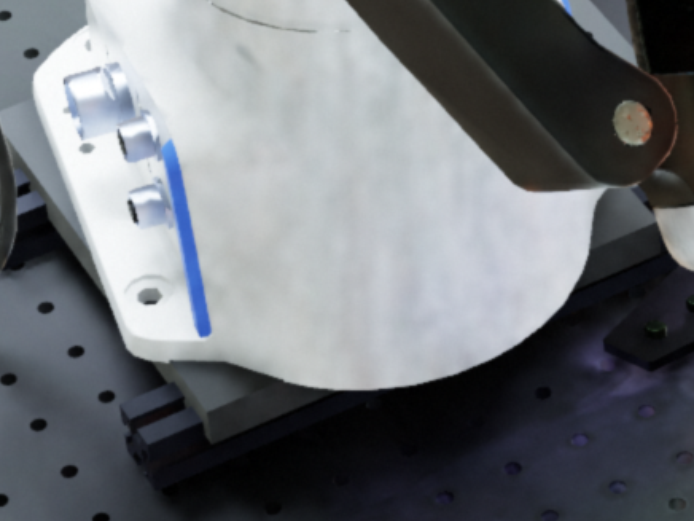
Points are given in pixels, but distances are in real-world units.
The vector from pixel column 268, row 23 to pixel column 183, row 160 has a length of 0.07 m.
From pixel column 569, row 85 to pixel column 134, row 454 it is 0.93 m.
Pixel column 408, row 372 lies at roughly 1.40 m from the camera.
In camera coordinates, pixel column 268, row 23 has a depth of 1.32 m.
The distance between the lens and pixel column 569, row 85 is 0.50 m.
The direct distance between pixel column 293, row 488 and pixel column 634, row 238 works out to 0.14 m.
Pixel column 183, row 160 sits 1.37 m from the camera.
